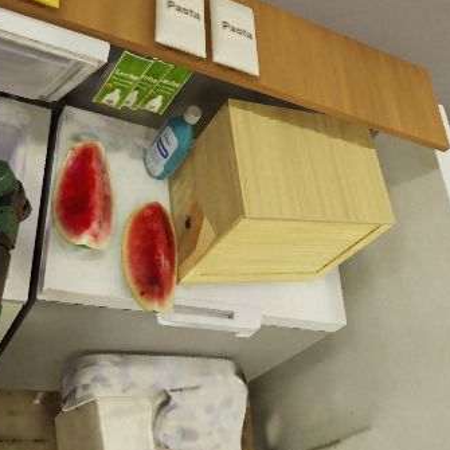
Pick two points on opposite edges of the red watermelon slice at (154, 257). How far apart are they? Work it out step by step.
Physical span ≈ 13.2 cm
Edge pixels: (120, 257), (176, 257)
Apparent span = 176 − 120 = 56 px
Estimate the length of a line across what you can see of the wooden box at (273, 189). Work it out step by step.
Physical span ≈ 54.5 cm
Edge pixels: (169, 192), (385, 186)
Apparent span = √((385 − 169)² + (192 − 186)²) = 216 px
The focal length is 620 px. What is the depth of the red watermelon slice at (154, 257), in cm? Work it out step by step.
Depth = focal length × physical span ÷ apparent span = 620 × 13.2 ÷ 56 = 146.1 cm
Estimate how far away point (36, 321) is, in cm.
145.3
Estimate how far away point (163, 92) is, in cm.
132.6
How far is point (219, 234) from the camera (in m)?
1.32
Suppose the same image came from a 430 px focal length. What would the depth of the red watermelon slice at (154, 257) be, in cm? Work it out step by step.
Depth = focal length × physical span ÷ apparent span = 430 × 13.2 ÷ 56 = 101.4 cm
